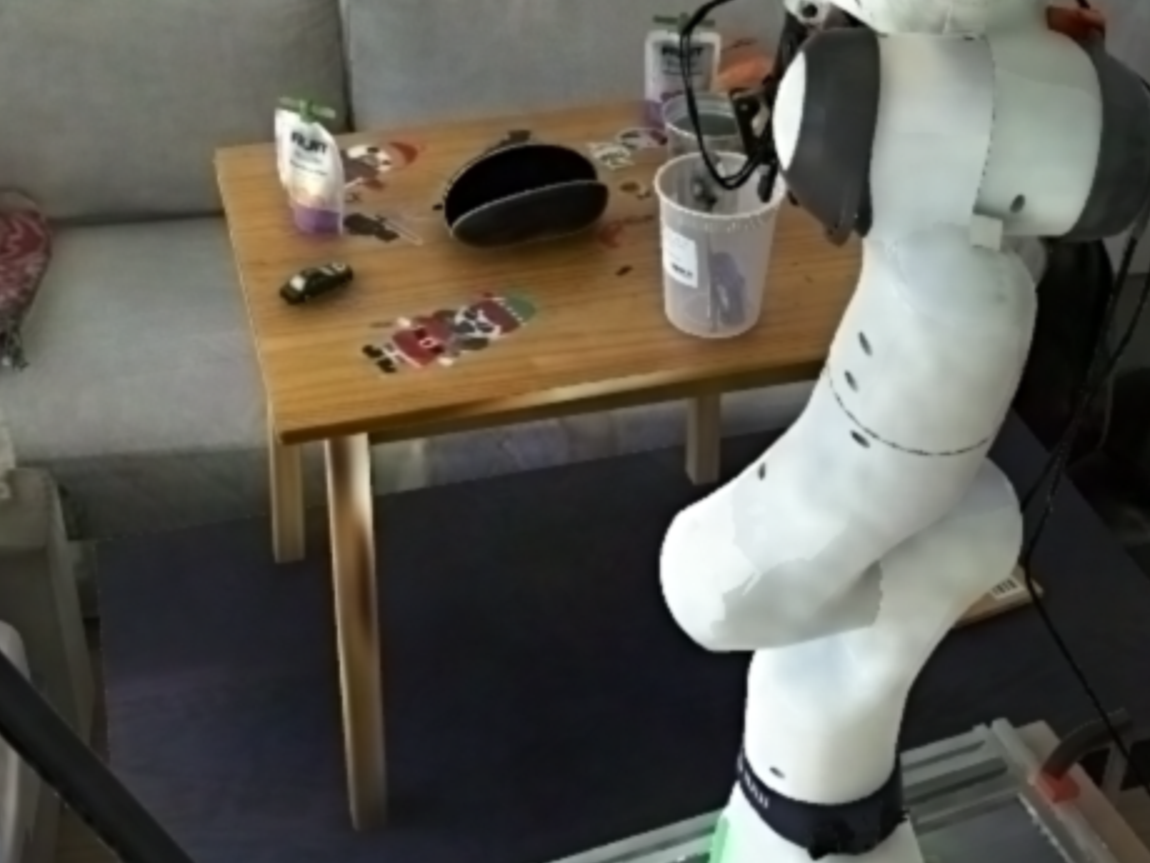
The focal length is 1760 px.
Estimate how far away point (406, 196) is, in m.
1.793
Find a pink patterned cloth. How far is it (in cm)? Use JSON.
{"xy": [11, 268], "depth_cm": 253.6}
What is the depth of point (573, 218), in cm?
170.4
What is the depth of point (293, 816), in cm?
179.4
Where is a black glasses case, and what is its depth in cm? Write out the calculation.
Pixel: (551, 206)
Edges: (433, 210), (597, 178)
Apparent size = √((597 - 433)² + (210 - 178)²) = 167 px
Physical size ≈ 16.9 cm
Depth = focal length × physical size / apparent size = 1760 × 16.9 / 167 = 178.1 cm
